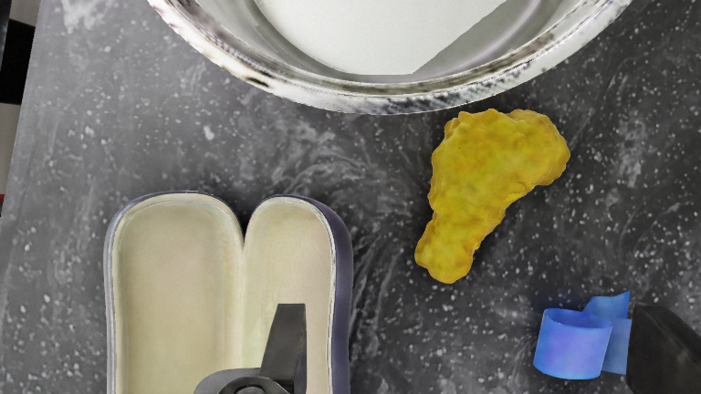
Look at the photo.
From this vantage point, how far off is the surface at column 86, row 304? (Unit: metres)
approximately 0.311 metres

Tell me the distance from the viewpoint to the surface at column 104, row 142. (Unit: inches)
approximately 12.0 inches

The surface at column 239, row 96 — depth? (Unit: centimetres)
approximately 29.8 centimetres

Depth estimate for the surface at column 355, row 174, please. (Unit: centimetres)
approximately 29.6 centimetres

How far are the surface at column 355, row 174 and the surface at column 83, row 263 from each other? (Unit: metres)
approximately 0.132 metres

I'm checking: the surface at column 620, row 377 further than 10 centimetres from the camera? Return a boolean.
true

